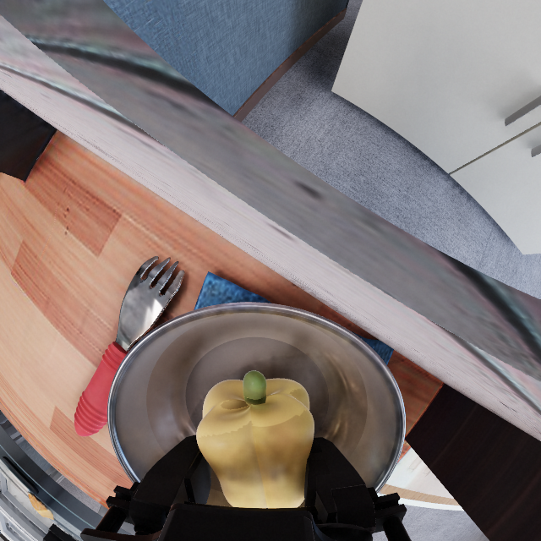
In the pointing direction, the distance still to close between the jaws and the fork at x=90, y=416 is 2.0 centimetres.
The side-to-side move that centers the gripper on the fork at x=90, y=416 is 10.4 centimetres left.
